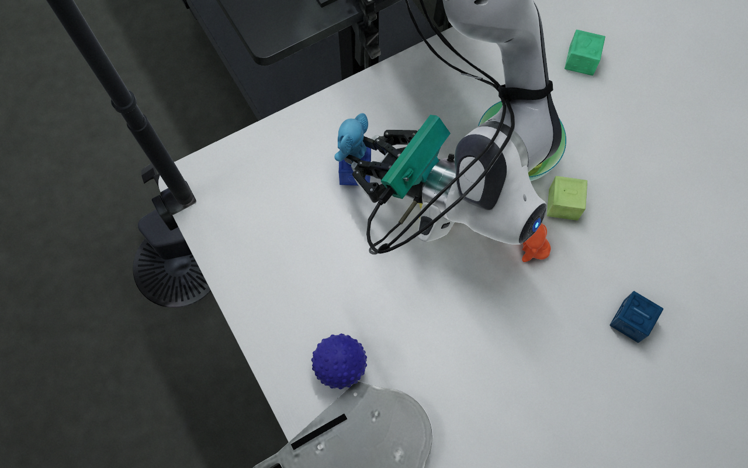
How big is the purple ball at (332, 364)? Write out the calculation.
Real size ≈ 8.4 cm
Endpoints: (315, 373), (363, 349)
Size in the image = √((363 − 315)² + (373 − 349)²) = 54 px
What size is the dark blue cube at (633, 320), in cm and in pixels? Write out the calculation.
Real size ≈ 7.3 cm
Endpoints: (625, 335), (647, 298)
Size in the image = √((647 − 625)² + (335 − 298)²) = 43 px
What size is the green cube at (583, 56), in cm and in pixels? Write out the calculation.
Real size ≈ 7.4 cm
Endpoints: (580, 73), (589, 32)
Size in the image = √((589 − 580)² + (73 − 32)²) = 42 px
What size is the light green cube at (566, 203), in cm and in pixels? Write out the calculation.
Real size ≈ 7.4 cm
Endpoints: (564, 218), (570, 177)
Size in the image = √((570 − 564)² + (218 − 177)²) = 41 px
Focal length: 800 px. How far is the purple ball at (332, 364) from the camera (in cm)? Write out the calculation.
Distance = focal length × real size ÷ size in the image = 800 × 8.4 ÷ 54 = 124.4 cm
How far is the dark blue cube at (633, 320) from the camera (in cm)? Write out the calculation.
Distance = focal length × real size ÷ size in the image = 800 × 7.3 ÷ 43 = 135.8 cm
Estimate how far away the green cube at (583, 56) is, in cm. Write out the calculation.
Distance = focal length × real size ÷ size in the image = 800 × 7.4 ÷ 42 = 141.0 cm
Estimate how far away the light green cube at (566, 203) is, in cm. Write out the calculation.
Distance = focal length × real size ÷ size in the image = 800 × 7.4 ÷ 41 = 144.4 cm
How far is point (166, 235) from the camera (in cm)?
205.8
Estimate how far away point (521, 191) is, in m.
1.124
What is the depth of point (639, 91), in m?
1.482
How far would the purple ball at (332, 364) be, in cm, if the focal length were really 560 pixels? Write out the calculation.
Distance = focal length × real size ÷ size in the image = 560 × 8.4 ÷ 54 = 87.1 cm
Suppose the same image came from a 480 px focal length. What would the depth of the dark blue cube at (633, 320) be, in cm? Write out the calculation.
Distance = focal length × real size ÷ size in the image = 480 × 7.3 ÷ 43 = 81.5 cm
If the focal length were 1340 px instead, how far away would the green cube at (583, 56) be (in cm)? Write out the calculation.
Distance = focal length × real size ÷ size in the image = 1340 × 7.4 ÷ 42 = 236.1 cm
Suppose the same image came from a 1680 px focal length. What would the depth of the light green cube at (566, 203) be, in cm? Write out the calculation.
Distance = focal length × real size ÷ size in the image = 1680 × 7.4 ÷ 41 = 303.2 cm
